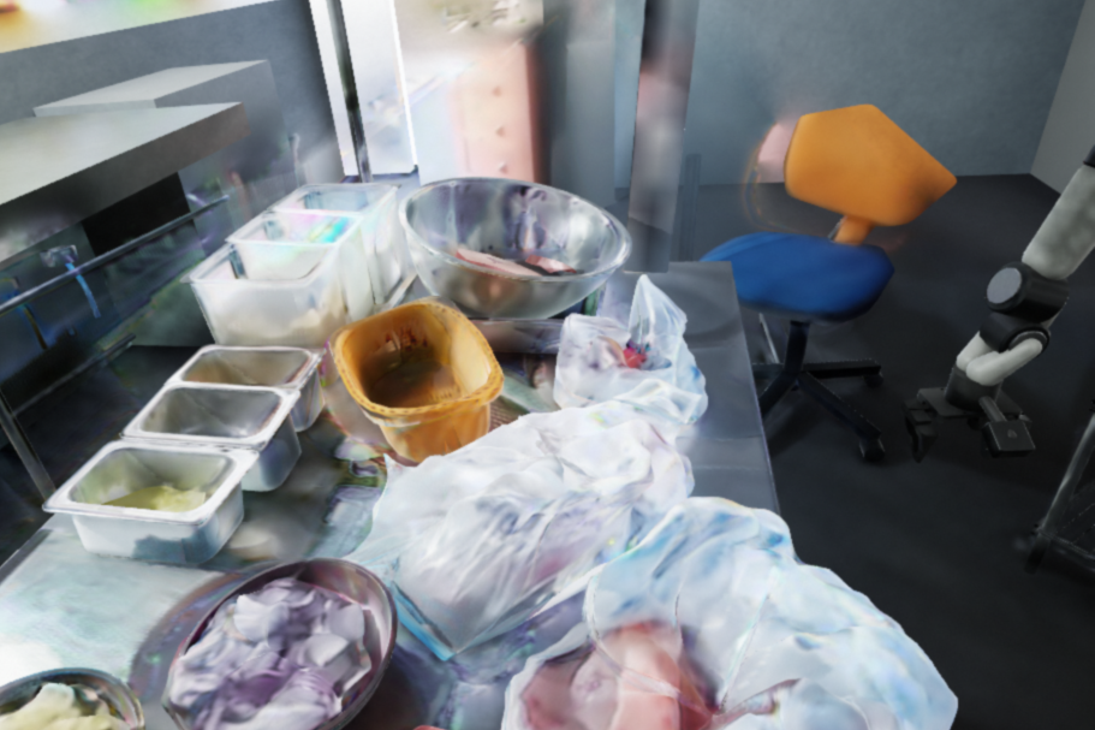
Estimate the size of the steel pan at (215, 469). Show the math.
Actual span ≈ 17.3 cm
Edges: (54, 492), (242, 509)
Apparent span = √((242 − 54)² + (509 − 492)²) = 189 px
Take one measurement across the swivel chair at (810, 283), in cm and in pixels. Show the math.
Actual span ≈ 80.5 cm
Edges: (779, 403), (858, 104)
Apparent span = √((858 − 779)² + (403 − 104)²) = 309 px
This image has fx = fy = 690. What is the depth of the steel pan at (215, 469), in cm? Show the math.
Depth = focal length × actual span / apparent span = 690 × 17.3 / 189 = 63.2 cm
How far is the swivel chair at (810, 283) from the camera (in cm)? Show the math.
Depth = focal length × actual span / apparent span = 690 × 80.5 / 309 = 179.8 cm
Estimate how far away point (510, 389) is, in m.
0.848
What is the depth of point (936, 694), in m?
0.369
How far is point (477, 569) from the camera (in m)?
0.508
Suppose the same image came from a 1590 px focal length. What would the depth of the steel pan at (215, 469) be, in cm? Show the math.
Depth = focal length × actual span / apparent span = 1590 × 17.3 / 189 = 145.5 cm
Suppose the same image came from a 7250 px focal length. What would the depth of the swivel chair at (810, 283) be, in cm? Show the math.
Depth = focal length × actual span / apparent span = 7250 × 80.5 / 309 = 1888.8 cm
